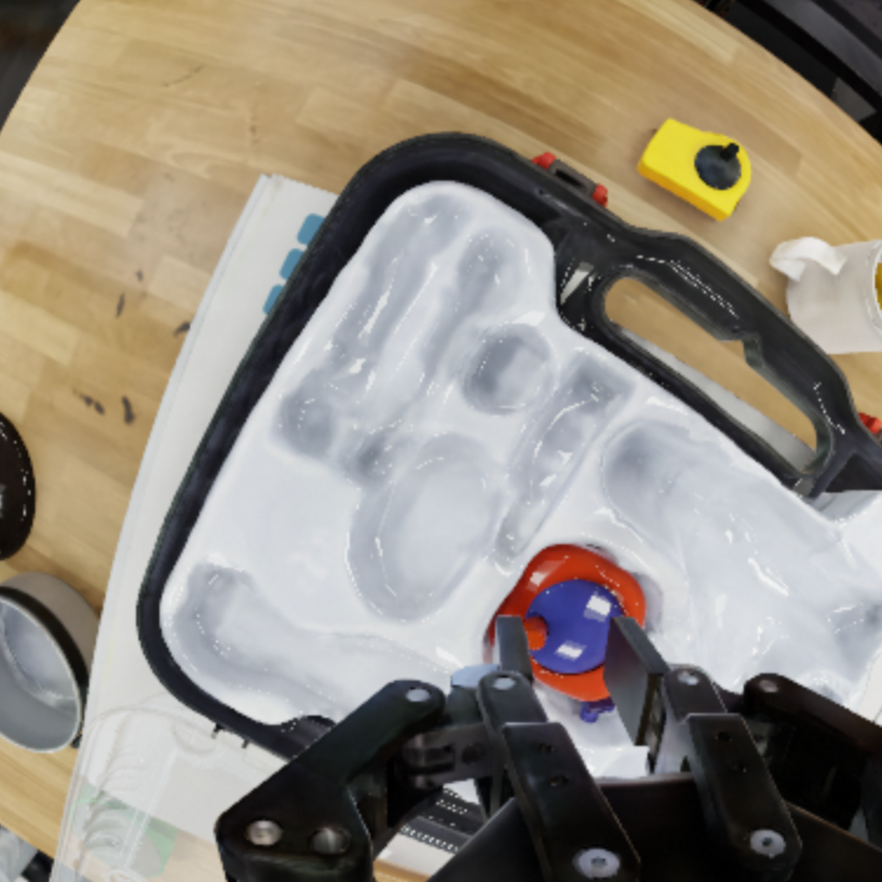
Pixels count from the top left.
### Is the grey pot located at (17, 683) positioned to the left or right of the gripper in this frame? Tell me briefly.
Left!

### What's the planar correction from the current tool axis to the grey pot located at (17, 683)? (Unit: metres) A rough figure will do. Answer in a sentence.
It's 0.38 m to the left and 0.13 m down in the gripper's frame.

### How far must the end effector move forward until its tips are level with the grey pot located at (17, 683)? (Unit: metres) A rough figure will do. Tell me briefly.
About 0.16 m.

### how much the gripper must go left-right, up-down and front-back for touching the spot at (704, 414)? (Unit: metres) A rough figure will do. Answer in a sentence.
The spot at (704, 414) is 0.06 m to the right, 0.07 m up and 0.04 m forward.

